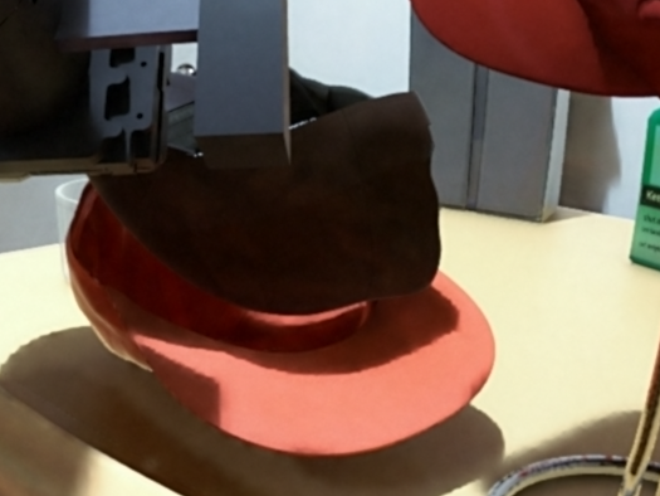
Input: Is the spot at (352, 49) less than 0.9 metres from the camera? (yes/no)
Output: No.
Input: Not the pixel distance, the real one: how far is the spot at (580, 359) from the spot at (504, 210)? Reply in plain English.
Output: ~0.482 metres
Input: Could you estimate how far the spot at (148, 63) is from the camera? Reply in plain English.
Output: About 0.260 metres from the camera.
Input: Camera-to-spot at (580, 359) range? Reply in plain English.
Output: Depth: 0.525 metres.
Input: Is the spot at (631, 471) at a shallower depth than the spot at (550, 204)? (yes/no)
Output: Yes.
Input: Looking at this photo, what's the depth of the spot at (504, 210)? Reply in plain English.
Output: Depth: 0.988 metres.
